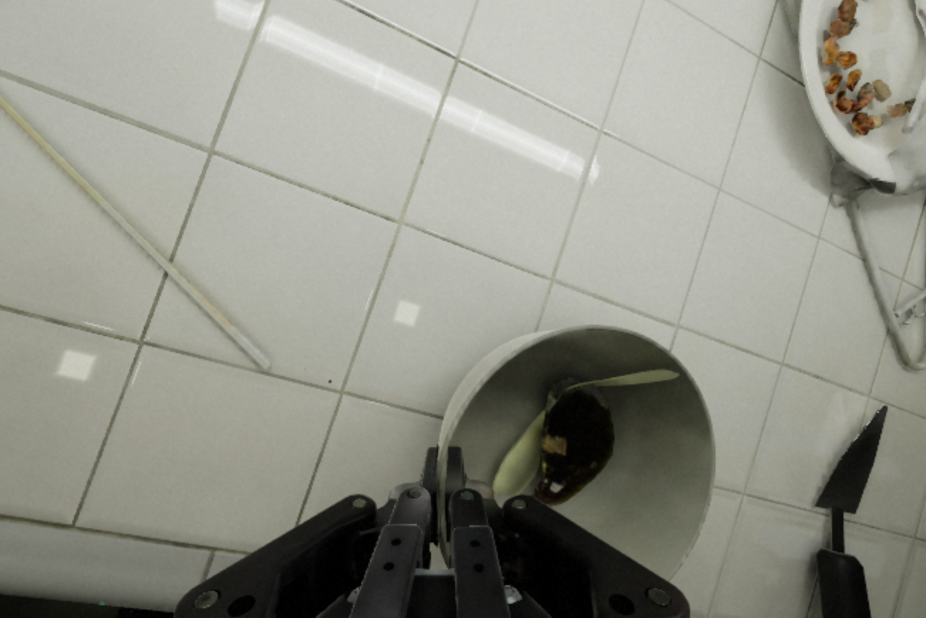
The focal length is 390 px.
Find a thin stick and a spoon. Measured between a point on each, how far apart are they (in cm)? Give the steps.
Thin stick: at (233, 328), depth ≈ 22.0 cm
Spoon: at (512, 470), depth ≈ 23.5 cm
Gap across the image ≈ 18.2 cm
Depth gap = 23.5 - 22.0 = 1.5 cm
Total distance = √(gap across the image² + depth gap²) = √(18.2² + 1.5²) = 18.3 cm
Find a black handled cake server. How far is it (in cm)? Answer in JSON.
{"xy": [834, 573], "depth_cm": 31.8}
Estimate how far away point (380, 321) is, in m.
0.244
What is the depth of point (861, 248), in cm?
34.2
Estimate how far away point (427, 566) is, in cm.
13.6
